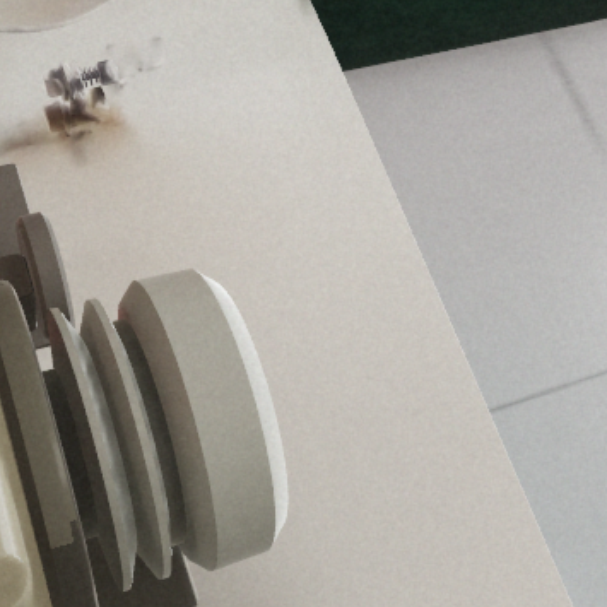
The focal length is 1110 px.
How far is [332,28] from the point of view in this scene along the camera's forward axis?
4.285 ft

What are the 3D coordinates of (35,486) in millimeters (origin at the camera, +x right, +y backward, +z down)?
(-57, -235, 39)

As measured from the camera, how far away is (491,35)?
1.462m

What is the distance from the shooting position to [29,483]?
236mm

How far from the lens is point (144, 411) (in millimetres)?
258

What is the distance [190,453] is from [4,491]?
4.4 cm

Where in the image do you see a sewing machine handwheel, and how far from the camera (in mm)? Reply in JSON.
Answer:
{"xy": [156, 472], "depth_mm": 253}

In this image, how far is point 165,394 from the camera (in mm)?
259

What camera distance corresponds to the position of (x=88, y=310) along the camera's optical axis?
28.0cm

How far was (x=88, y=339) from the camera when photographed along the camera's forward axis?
0.900 ft

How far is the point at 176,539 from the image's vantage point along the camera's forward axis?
27.6 cm

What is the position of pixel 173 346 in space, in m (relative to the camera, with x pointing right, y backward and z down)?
(-0.030, -0.259, 0.010)
